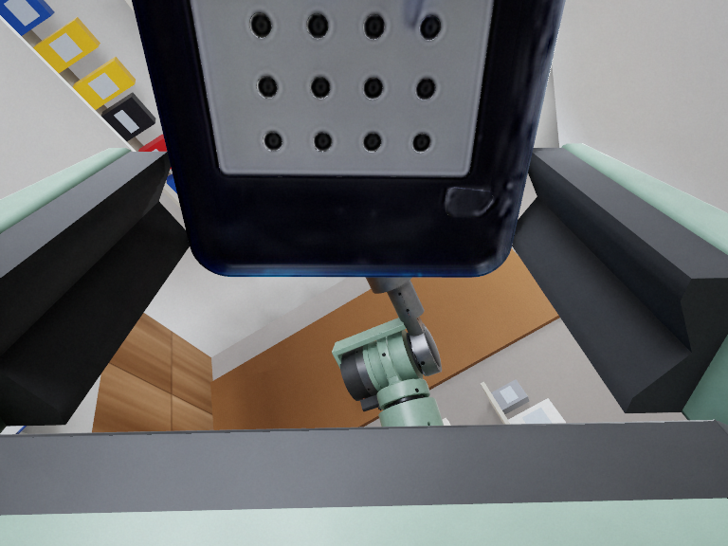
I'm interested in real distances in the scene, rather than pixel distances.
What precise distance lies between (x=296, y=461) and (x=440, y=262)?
0.257ft

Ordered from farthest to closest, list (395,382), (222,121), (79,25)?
(79,25) > (395,382) > (222,121)

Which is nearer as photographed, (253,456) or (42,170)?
(253,456)

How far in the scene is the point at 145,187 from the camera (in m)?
0.075

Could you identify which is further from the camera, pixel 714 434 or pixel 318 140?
pixel 318 140

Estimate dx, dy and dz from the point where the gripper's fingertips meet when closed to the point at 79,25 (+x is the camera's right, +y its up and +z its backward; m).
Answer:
(-1.009, 0.858, -1.383)

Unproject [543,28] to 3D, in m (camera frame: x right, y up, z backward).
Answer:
(0.032, 0.043, -0.074)

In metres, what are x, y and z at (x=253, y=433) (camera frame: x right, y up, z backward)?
(-0.007, -0.010, -0.027)

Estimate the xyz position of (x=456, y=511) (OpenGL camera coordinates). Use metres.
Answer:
(0.005, -0.013, -0.022)

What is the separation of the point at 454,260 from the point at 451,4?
0.051 metres

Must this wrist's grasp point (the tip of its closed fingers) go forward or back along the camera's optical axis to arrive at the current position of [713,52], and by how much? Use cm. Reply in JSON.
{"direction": "forward", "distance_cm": 135.5}

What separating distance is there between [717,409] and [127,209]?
0.089m

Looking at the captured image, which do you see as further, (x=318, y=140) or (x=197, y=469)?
(x=318, y=140)

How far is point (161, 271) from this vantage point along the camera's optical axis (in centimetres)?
8.1

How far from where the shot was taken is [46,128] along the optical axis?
2.498ft

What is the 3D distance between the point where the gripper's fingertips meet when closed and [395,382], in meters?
0.580

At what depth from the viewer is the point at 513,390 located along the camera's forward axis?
6.060 ft

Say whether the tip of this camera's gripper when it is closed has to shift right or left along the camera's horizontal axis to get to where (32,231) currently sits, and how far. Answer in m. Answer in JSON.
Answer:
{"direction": "left", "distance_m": 0.039}

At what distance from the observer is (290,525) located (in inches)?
0.86

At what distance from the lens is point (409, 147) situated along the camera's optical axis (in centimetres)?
8.5

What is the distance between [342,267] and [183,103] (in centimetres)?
4.7

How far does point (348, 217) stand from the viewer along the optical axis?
9.4 cm

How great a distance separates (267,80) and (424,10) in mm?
31

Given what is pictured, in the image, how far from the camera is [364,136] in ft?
0.277

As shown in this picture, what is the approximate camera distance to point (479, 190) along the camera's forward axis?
0.298 feet

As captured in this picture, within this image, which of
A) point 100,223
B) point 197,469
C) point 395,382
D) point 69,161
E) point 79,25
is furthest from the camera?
point 79,25
